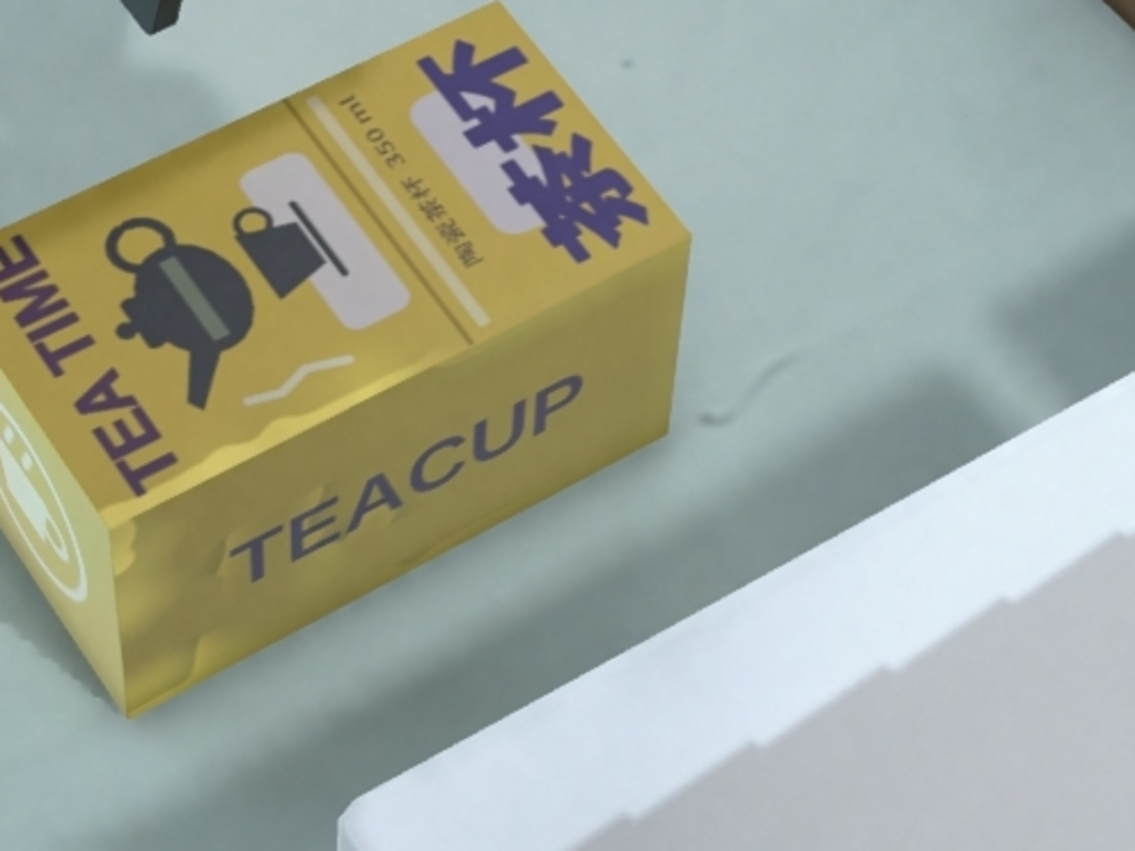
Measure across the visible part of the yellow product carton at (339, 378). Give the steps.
True size ~ 12.2 cm
Endpoints: (210, 133), (434, 557)
Apparent size = sqrt((434 - 210)**2 + (557 - 133)**2) = 480 px
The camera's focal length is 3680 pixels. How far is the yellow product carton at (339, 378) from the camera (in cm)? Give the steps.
Depth = focal length * true size / apparent size = 3680 * 12.2 / 480 = 93.5 cm
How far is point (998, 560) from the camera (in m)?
0.46
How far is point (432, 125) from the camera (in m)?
0.91
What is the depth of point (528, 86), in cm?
91.8
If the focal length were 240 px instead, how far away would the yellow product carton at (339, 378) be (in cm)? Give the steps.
Depth = focal length * true size / apparent size = 240 * 12.2 / 480 = 6.1 cm
